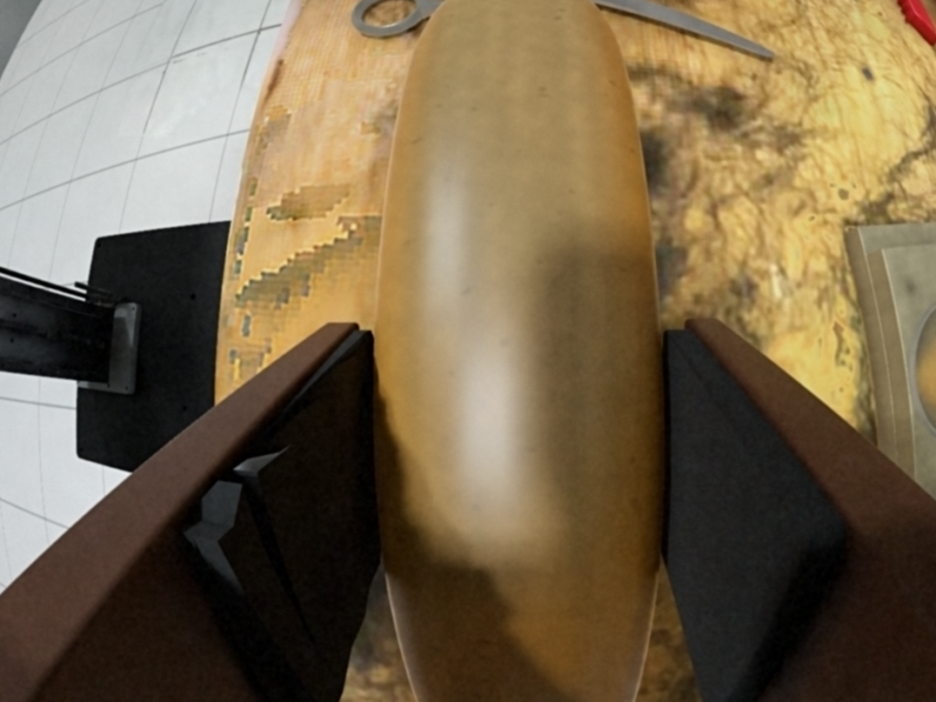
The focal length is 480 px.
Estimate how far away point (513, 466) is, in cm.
4.4
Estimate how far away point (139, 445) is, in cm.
66.0
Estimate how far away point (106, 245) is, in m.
0.728
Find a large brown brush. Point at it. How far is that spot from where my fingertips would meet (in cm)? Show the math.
Where the fingertips would meet: at (522, 424), depth ≈ 5.9 cm
Large brown brush: at (483, 304), depth ≈ 4.7 cm
Ahead = object depth − fingertip depth = 4.7 − 5.9 = -1.2 cm
Right of the fingertips ≈ -0.4 cm
Down from the fingertips ≈ -1.5 cm
Distance = √(ahead² + right² + down²) = √((-1.2)² + (-0.4)² + (-1.5)²) = 2.0 cm
